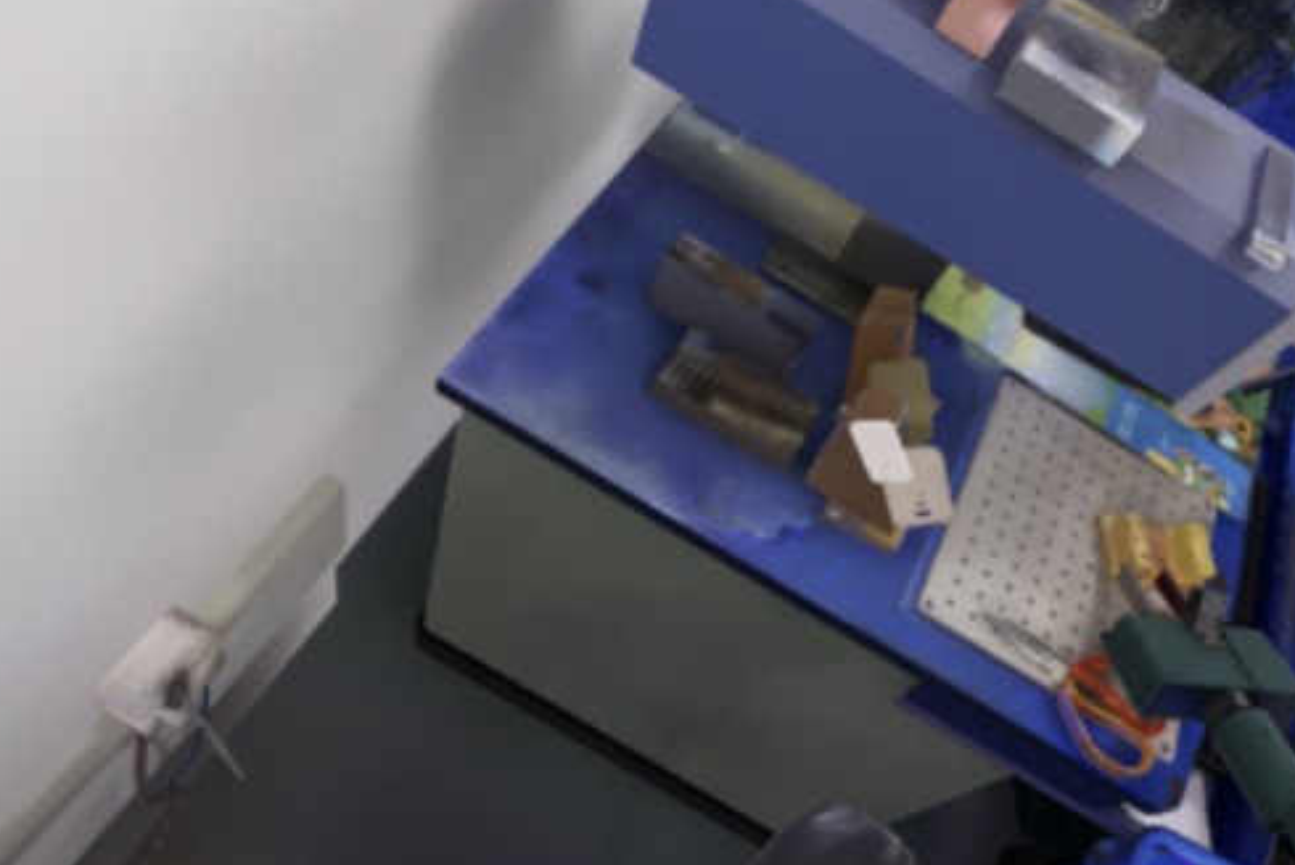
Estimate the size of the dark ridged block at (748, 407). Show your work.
True size ≈ 14.0 cm
Endpoints: (668, 358), (803, 440)
Apparent size = √((803 - 668)² + (440 - 358)²) = 158 px
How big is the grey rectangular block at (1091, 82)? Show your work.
True size ≈ 9.1 cm
Endpoints: (1022, 39), (1146, 117)
Apparent size = √((1146 - 1022)² + (117 - 39)²) = 146 px
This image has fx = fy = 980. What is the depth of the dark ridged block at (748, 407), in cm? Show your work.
Depth = focal length × true size / apparent size = 980 × 14.0 / 158 = 86.8 cm
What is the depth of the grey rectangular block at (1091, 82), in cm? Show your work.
Depth = focal length × true size / apparent size = 980 × 9.1 / 146 = 61.1 cm
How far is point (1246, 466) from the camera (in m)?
1.096
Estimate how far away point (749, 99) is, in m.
0.692
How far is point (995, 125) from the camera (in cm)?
63.1
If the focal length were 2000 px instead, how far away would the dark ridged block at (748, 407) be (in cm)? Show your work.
Depth = focal length × true size / apparent size = 2000 × 14.0 / 158 = 177.2 cm
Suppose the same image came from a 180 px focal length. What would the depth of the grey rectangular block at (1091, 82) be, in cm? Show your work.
Depth = focal length × true size / apparent size = 180 × 9.1 / 146 = 11.2 cm
